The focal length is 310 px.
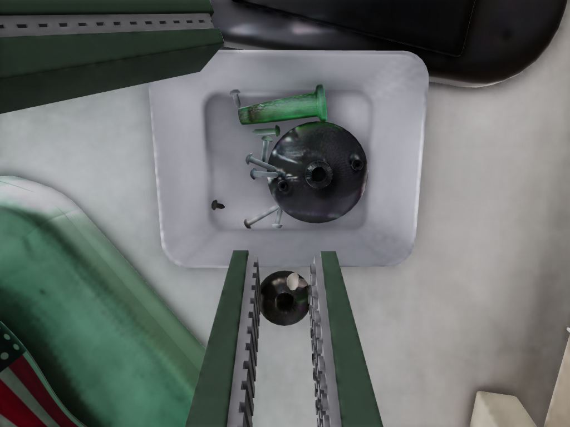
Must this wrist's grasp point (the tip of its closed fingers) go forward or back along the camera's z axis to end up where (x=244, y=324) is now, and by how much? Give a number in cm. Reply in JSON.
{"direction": "back", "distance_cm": 2.3}

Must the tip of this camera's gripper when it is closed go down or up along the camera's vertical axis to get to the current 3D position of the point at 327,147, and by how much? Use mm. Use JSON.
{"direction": "up", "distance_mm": 56}

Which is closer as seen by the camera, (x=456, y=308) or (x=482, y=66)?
(x=482, y=66)

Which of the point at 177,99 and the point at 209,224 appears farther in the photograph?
the point at 209,224

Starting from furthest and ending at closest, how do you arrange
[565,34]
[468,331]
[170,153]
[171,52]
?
[468,331], [565,34], [170,153], [171,52]

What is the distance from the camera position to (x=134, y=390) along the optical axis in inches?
6.05

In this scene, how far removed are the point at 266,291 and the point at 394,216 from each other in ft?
0.239

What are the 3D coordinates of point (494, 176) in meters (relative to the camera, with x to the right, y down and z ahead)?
(0.113, -0.020, 0.166)

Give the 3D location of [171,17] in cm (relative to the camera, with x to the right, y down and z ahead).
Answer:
(-3.4, -5.8, 9.1)

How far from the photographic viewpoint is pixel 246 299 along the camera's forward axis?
82 millimetres

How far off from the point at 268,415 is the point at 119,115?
0.637ft

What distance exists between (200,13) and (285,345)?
168 mm

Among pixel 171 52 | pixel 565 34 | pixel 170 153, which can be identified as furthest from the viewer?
pixel 565 34

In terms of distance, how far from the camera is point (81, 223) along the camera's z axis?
0.159m

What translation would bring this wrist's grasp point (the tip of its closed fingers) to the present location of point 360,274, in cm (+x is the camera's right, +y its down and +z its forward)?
(4.3, 1.2, 7.6)

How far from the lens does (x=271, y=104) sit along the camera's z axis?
0.473 feet

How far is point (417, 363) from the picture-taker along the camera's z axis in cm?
18.7

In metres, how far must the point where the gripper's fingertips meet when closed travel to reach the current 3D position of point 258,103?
0.096

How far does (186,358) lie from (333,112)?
5.94 inches

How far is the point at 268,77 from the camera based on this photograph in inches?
5.37

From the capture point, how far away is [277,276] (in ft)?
0.345

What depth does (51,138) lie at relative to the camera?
0.517 feet

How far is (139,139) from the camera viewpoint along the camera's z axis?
0.159 m

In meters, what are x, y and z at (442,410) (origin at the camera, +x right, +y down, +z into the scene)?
(0.099, 0.125, 0.194)

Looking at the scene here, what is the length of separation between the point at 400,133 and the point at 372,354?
0.131 metres

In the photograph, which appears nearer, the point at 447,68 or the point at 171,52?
the point at 171,52

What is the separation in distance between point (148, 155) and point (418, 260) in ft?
0.519
